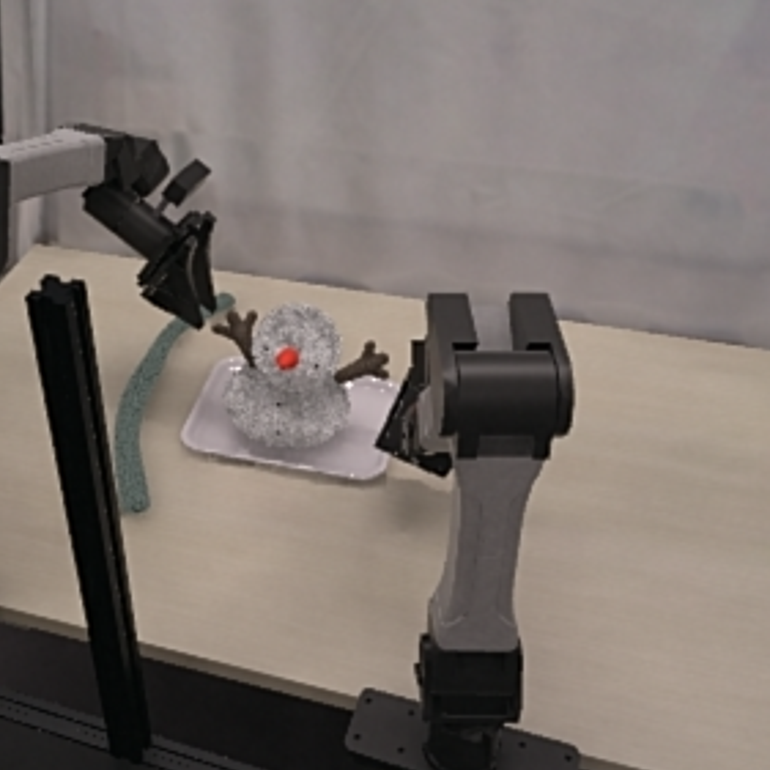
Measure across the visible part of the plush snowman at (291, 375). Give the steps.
Physical size: about 20.3 cm
Opposite edges: (224, 384), (383, 365)
Apparent size = sqrt((383 - 224)^2 + (384 - 365)^2) = 160 px
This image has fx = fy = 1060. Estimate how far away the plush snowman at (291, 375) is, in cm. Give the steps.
Distance from the camera = focal length * physical size / apparent size = 1060 * 20.3 / 160 = 134.5 cm
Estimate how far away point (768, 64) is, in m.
1.272
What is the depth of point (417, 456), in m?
1.006
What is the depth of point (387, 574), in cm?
117.0
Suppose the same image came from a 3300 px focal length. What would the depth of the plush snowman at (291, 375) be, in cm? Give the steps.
Distance from the camera = focal length * physical size / apparent size = 3300 * 20.3 / 160 = 418.7 cm
